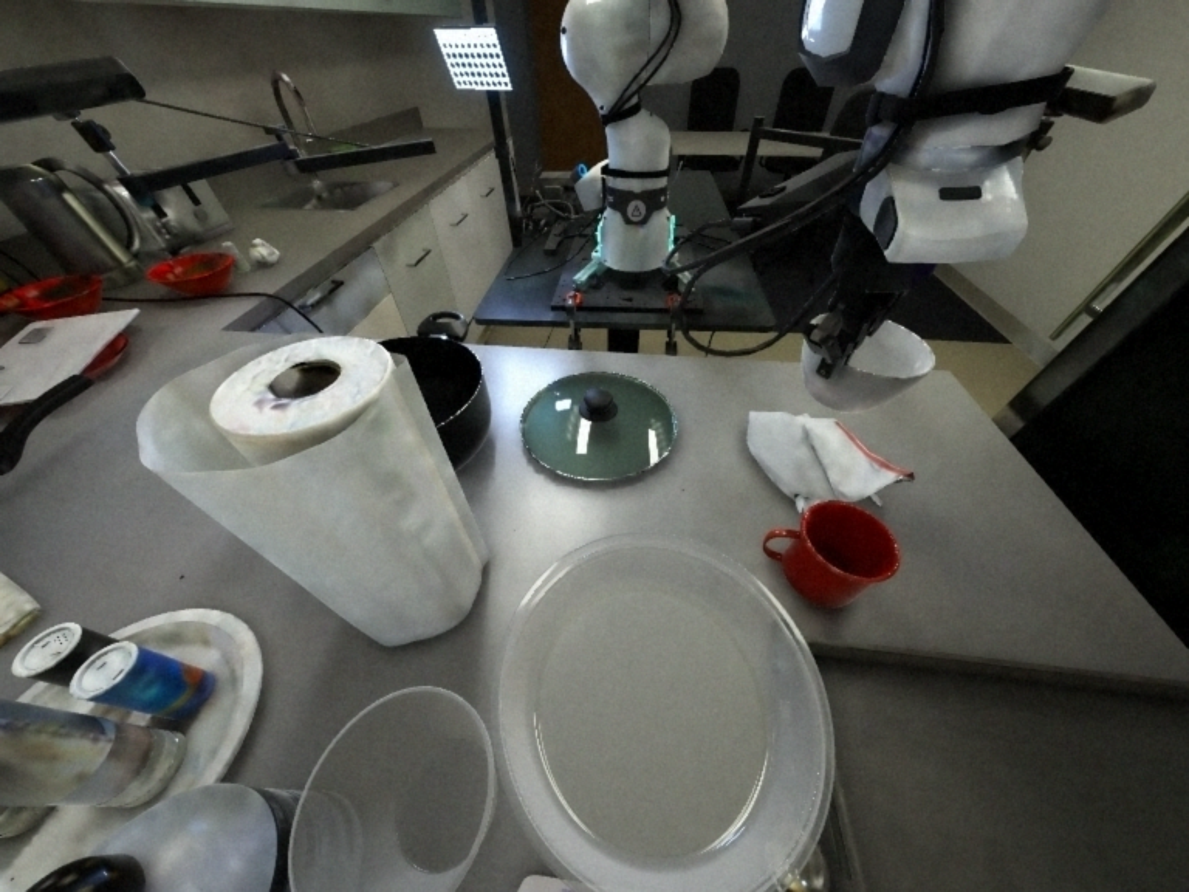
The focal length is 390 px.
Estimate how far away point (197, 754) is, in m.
0.340
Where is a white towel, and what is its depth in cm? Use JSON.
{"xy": [822, 457], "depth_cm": 53.2}
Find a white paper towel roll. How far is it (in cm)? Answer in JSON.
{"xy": [373, 544], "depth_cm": 27.8}
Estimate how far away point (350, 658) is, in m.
0.394
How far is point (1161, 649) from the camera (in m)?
0.394
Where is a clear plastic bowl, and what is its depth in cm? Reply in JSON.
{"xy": [651, 648], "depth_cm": 37.9}
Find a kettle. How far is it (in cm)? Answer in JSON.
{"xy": [31, 197], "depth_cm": 83.1}
